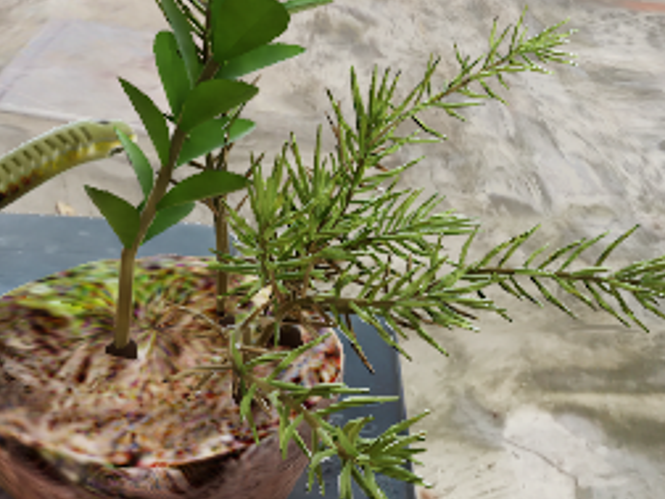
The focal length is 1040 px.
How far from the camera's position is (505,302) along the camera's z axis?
6.771ft

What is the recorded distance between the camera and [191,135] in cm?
38.8

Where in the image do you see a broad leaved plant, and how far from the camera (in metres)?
(199, 101), 0.359 metres

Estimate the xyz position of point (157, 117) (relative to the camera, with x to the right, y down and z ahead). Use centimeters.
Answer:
(-5.7, -4.3, 35.7)

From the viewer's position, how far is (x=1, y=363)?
38.0 cm

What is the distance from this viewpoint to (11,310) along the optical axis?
41.0cm

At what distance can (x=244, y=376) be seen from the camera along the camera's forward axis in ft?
1.00

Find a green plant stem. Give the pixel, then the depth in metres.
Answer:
[391,452], 0.250 metres

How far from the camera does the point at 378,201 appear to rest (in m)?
0.39

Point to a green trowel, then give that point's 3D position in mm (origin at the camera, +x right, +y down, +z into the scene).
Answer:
(35, 167), at (-162, -44, 601)

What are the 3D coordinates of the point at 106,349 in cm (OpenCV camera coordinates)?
(-8.1, 3.7, 38.7)

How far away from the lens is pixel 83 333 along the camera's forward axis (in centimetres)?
39.6

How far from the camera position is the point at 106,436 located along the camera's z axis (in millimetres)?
350
